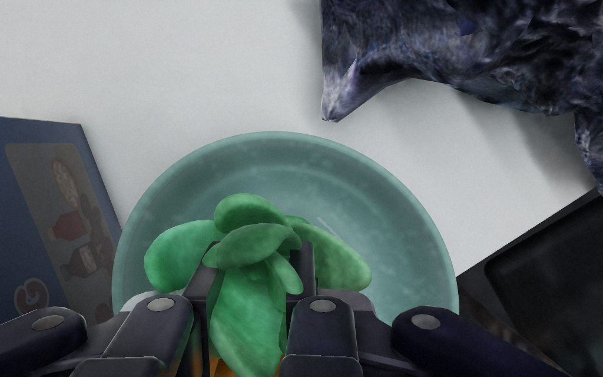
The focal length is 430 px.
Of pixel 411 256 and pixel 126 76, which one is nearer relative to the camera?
pixel 411 256

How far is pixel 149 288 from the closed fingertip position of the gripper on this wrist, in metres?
0.118

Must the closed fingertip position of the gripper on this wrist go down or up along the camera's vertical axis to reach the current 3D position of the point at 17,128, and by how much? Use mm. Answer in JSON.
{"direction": "up", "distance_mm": 55}

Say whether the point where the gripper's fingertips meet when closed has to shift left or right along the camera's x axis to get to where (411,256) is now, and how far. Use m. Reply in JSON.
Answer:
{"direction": "right", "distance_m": 0.070}

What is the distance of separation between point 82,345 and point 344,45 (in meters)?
0.187

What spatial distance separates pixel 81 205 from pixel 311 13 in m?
0.181

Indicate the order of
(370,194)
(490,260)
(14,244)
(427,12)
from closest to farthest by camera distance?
(14,244) → (427,12) → (370,194) → (490,260)

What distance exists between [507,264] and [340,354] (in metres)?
0.722

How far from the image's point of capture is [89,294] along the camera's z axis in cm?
22.0

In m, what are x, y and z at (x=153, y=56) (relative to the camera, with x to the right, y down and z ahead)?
(-0.094, -0.084, 0.273)

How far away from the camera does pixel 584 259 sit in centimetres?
70.0

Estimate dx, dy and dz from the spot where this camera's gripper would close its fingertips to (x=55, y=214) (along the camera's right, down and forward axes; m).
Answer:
(-0.111, -0.013, 0.084)

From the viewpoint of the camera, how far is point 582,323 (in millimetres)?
712

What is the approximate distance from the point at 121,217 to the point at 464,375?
0.261m

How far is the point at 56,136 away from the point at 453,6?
8.54 inches

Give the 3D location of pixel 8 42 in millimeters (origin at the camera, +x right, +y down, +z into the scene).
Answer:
(-184, -92, 269)

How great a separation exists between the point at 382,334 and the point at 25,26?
294mm

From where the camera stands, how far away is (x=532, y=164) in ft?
0.947

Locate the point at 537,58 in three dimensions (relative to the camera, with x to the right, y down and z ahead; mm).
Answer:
(121, -67, 220)

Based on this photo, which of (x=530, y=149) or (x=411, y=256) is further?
(x=530, y=149)

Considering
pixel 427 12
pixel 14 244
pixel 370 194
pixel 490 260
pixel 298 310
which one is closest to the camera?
pixel 298 310

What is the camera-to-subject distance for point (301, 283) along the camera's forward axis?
9.6 cm

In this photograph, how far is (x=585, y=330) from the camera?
28.10 inches

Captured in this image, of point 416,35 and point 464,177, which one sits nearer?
point 416,35

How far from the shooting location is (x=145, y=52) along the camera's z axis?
0.272 m

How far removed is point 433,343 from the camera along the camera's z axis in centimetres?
7.1

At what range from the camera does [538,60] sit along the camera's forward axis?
0.722ft
